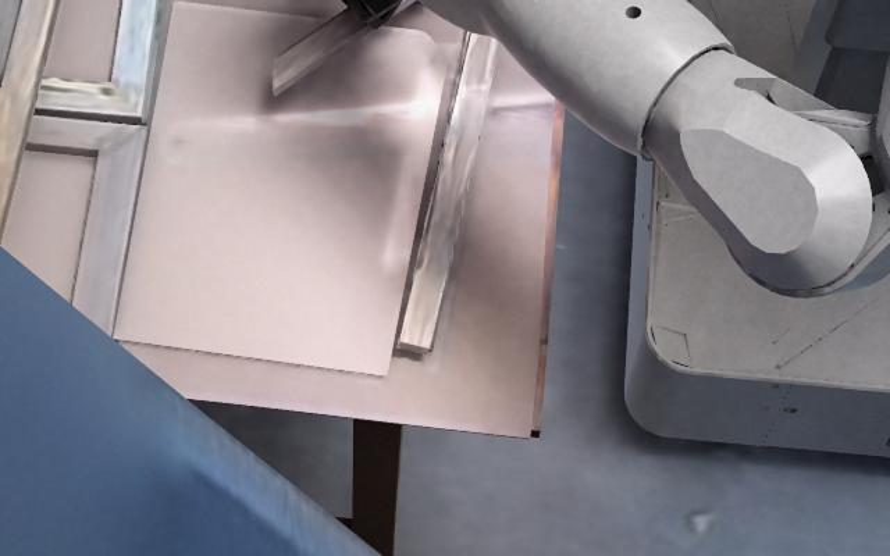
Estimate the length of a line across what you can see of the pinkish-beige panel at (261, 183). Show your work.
True size: about 22.3 cm
Opposite edges: (144, 162), (418, 212)
Size in pixels = sqrt((418 - 144)^2 + (212 - 162)^2) = 279 px
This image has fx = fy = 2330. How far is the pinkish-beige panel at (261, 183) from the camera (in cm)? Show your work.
Distance = focal length * true size / size in pixels = 2330 * 22.3 / 279 = 186.2 cm
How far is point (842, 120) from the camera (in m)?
1.45
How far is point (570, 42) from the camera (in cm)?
153.1
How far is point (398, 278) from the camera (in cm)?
184.0
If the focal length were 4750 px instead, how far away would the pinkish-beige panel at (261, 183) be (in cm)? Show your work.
Distance = focal length * true size / size in pixels = 4750 * 22.3 / 279 = 379.7 cm
